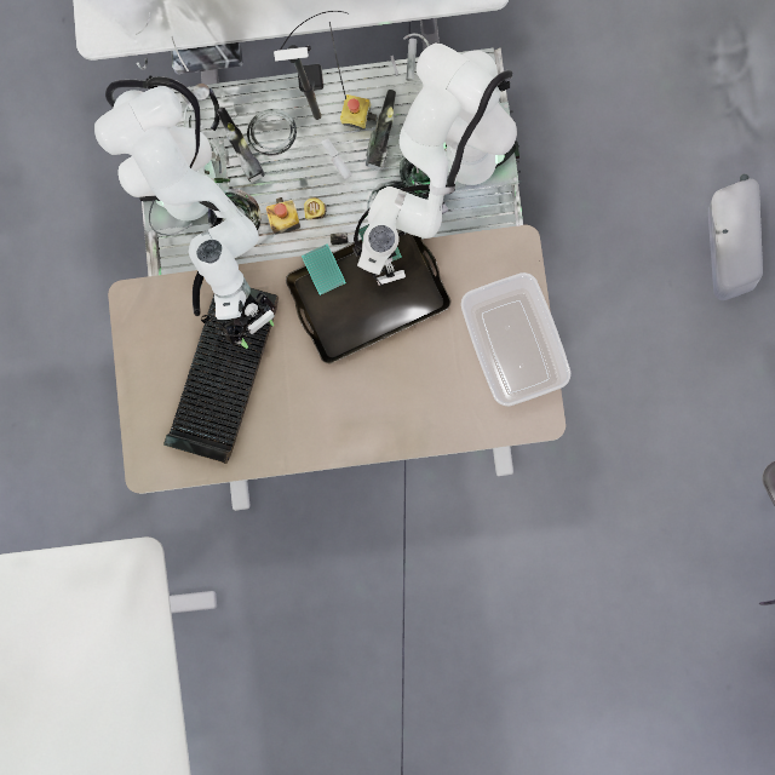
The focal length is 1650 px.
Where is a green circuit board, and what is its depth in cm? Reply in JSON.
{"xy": [322, 275], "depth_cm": 454.5}
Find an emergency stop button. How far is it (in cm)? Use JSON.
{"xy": [287, 218], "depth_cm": 467.4}
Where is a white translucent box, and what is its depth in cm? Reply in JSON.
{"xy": [512, 373], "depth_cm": 447.3}
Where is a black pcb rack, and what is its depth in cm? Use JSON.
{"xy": [188, 440], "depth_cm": 447.5}
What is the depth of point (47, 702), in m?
4.43
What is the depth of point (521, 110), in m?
5.52
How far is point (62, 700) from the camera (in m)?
4.43
